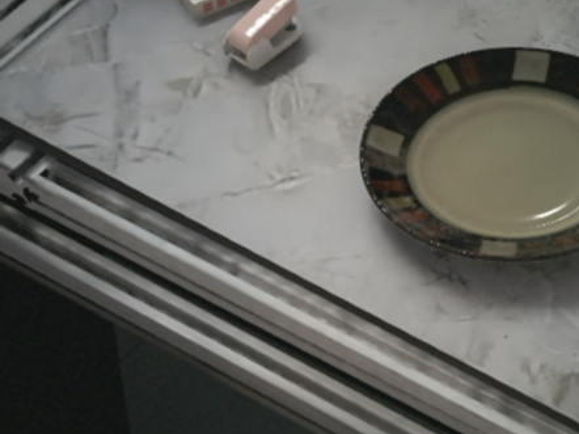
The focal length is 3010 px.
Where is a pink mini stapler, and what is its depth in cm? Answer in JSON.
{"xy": [275, 21], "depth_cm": 230.7}
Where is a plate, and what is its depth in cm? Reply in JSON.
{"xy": [537, 119], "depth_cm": 225.8}
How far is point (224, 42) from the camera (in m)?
2.310
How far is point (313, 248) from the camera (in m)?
2.184
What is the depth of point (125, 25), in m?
2.356
